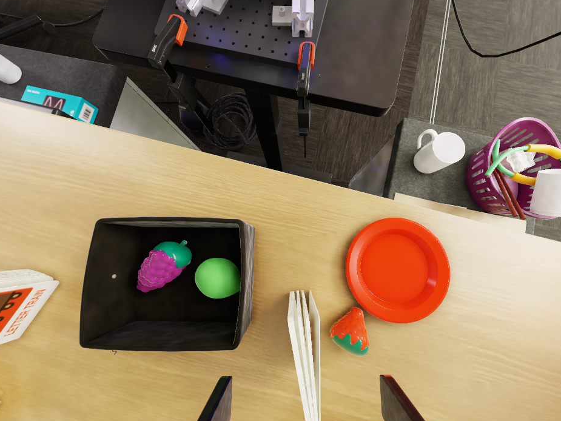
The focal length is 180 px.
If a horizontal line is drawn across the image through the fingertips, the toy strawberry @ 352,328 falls above it.
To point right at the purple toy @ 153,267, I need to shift 0.171 m left and 0.061 m up.
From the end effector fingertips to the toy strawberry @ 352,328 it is 0.118 m.
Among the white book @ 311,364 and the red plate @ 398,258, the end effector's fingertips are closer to the white book.
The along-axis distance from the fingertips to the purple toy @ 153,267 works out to 0.089 m.
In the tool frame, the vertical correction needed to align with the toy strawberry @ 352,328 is 0.010 m down.
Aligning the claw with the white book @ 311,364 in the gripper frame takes 0.007 m right and 0.011 m down.
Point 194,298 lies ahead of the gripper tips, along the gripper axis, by 0.133 m.
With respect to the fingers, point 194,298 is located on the left.
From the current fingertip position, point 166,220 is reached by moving 0.147 m left, 0.114 m up and 0.069 m forward.
